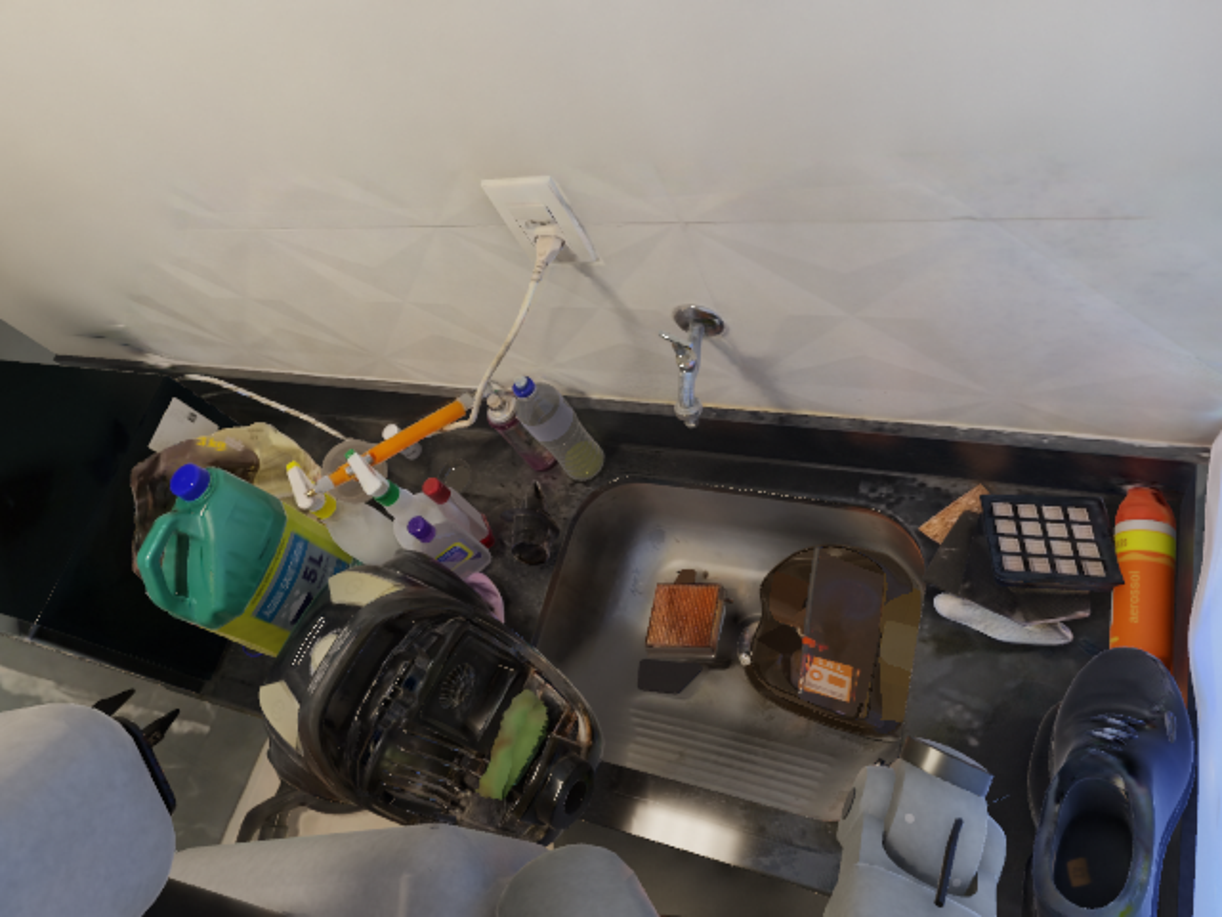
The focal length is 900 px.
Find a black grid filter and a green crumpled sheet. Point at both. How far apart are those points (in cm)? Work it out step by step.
Black grid filter: pixel (1020, 537), depth ≈ 98.8 cm
Green crumpled sheet: pixel (499, 778), depth ≈ 106.6 cm
Offset in the image plane ≈ 65.1 cm
Depth offset = 106.6 - 98.8 = 7.8 cm
Distance = sqrt(offset in the image plane^2 + depth offset^2) = sqrt(65.1^2 + 7.8^2) = 65.6 cm
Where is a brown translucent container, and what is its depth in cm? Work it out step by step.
Location: (839, 618)
Edge pixels: (818, 723), (852, 546)
Size in the image = sqrt((852 - 818)^2 + (723 - 546)^2) = 180 px
Real size ≈ 24.5 cm
Depth = focal length * real size / size in the image = 900 * 24.5 / 180 = 122.5 cm
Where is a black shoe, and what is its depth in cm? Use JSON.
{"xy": [1108, 776], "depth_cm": 72.8}
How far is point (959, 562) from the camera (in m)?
1.035
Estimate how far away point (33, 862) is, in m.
0.377
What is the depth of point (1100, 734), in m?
0.760
